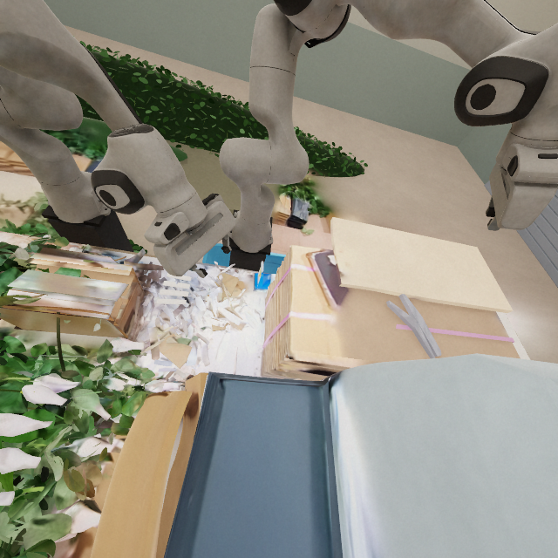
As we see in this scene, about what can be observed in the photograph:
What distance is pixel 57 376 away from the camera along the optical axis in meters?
0.50

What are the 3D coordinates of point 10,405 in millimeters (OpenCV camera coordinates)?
(-520, 245, 442)

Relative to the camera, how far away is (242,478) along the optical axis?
30.9 cm

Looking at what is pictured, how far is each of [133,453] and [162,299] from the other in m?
0.39

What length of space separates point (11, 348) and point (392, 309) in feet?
2.80

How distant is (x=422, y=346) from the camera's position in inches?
20.82

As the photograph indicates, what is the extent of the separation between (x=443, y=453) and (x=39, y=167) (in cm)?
102.6

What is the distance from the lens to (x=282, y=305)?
1.931 ft

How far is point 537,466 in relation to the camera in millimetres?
176

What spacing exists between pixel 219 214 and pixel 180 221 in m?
0.11

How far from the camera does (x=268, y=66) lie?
506mm

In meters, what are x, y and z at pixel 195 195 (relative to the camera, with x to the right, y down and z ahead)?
(-0.163, -0.163, 0.448)

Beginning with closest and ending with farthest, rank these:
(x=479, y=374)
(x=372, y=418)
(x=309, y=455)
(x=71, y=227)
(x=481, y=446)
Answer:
(x=481, y=446) → (x=479, y=374) → (x=372, y=418) → (x=309, y=455) → (x=71, y=227)

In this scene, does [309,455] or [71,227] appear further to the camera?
[71,227]

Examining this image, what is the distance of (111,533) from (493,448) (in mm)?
571

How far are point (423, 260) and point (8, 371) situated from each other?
3.329ft

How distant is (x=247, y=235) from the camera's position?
836mm

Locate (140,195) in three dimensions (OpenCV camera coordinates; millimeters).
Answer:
(-250, -150, 414)

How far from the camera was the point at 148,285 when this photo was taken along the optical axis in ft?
2.33

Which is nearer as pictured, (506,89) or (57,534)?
(506,89)

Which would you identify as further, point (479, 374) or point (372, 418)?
point (372, 418)

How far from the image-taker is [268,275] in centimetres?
83.1

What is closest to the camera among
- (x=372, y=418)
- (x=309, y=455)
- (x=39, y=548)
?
(x=372, y=418)
